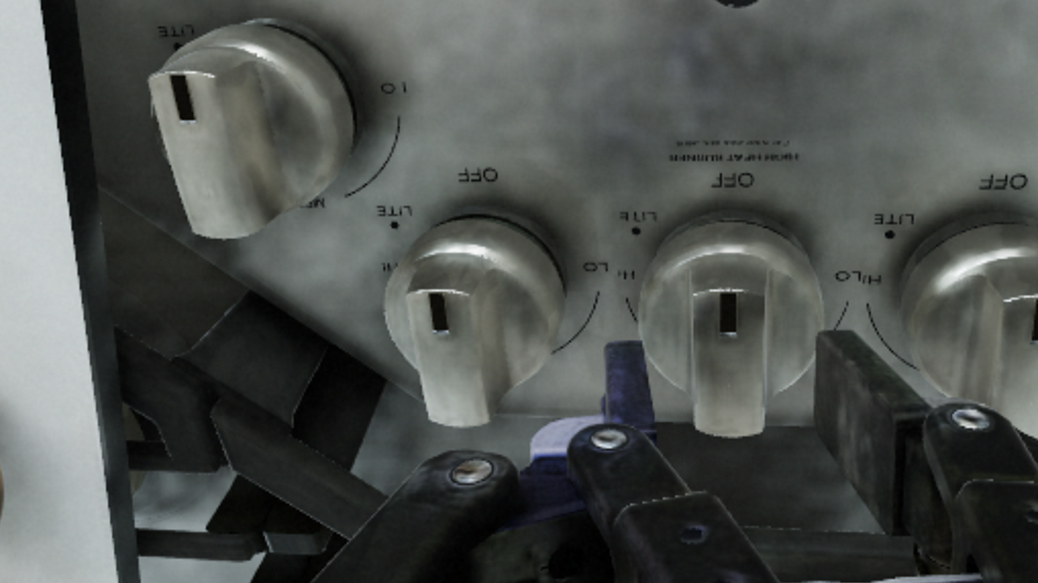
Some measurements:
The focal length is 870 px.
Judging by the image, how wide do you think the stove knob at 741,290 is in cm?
4.3 centimeters

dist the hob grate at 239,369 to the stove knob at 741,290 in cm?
13.7 centimeters

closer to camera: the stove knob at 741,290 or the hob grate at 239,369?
the stove knob

